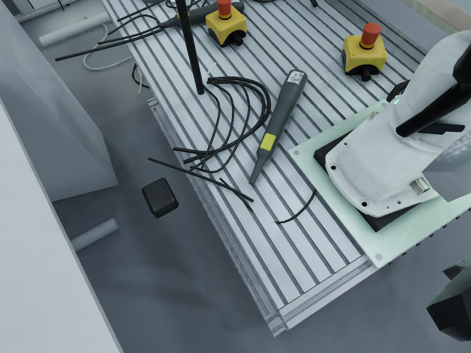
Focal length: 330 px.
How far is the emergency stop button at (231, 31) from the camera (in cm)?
82.5
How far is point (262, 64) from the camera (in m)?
0.786
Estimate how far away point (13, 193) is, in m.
0.616
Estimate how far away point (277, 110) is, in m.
0.657
